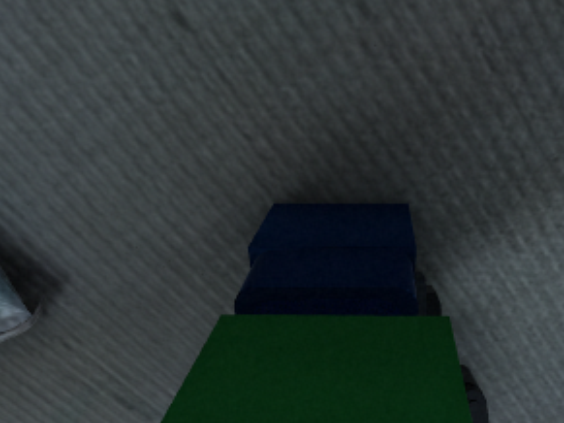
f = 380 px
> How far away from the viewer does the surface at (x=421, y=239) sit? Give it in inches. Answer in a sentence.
In camera coordinates, the surface at (x=421, y=239) has a depth of 6.9 in.
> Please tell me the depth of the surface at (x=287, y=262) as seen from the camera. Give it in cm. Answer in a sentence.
The range from the camera to the surface at (x=287, y=262) is 14.1 cm.
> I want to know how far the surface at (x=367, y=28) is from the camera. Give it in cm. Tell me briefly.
The surface at (x=367, y=28) sits 13.8 cm from the camera.
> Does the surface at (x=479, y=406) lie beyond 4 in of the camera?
yes
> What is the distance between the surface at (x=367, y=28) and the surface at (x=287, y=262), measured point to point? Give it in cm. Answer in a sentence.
A straight line from the surface at (x=367, y=28) to the surface at (x=287, y=262) would be 9.4 cm long.
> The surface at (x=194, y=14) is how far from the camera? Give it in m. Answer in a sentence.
The distance between the lens and the surface at (x=194, y=14) is 0.154 m.
